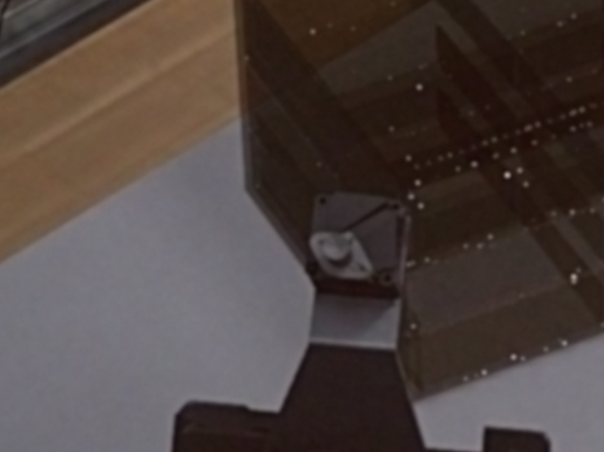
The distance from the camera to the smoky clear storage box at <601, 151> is 1.50 m.
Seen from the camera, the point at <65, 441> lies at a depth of 1.53 m.
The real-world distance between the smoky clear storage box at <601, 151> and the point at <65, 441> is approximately 0.22 m.
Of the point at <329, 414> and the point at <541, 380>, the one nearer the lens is the point at <329, 414>.
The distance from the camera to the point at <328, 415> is 1.23 m.
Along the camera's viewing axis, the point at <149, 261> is 1.60 m out.
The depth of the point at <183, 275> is 1.60 m.
